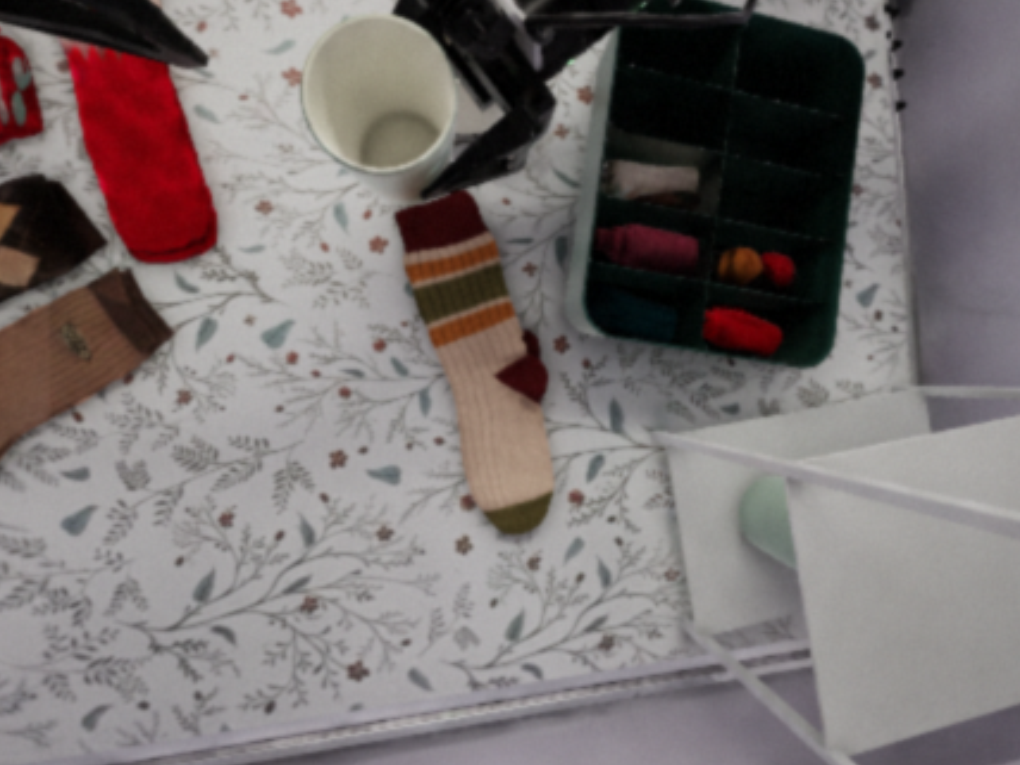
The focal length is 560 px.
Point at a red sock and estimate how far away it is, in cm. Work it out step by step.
Pixel: (146, 170)
Opposite edges: (91, 158), (188, 127)
Span in the image = sqrt((188 - 91)^2 + (158 - 127)^2) = 102 px
Physical span: about 8.3 cm
Depth = focal length * physical span / span in the image = 560 * 8.3 / 102 = 45.6 cm
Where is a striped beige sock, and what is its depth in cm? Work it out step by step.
Pixel: (465, 265)
Opposite edges: (446, 375), (540, 347)
Span in the image = sqrt((540 - 446)^2 + (375 - 347)^2) = 98 px
Physical span: about 9.2 cm
Depth = focal length * physical span / span in the image = 560 * 9.2 / 98 = 52.6 cm
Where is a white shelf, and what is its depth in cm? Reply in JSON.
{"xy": [1009, 566], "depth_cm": 38.6}
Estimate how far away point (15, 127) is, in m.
0.467
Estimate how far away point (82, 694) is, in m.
0.474
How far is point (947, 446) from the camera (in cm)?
37.9
